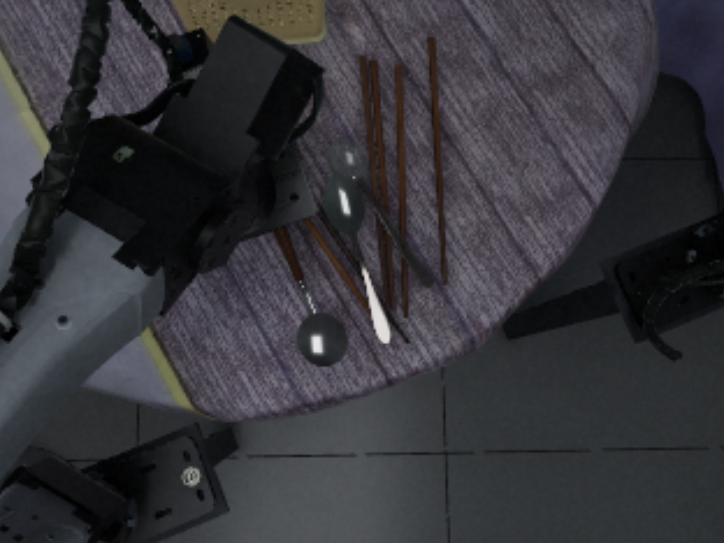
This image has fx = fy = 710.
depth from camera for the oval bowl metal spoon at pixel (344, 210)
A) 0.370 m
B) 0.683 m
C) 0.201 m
B
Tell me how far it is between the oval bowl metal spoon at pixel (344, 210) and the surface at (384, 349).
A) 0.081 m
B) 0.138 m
B
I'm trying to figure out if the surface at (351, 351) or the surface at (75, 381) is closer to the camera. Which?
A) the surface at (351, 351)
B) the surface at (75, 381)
B
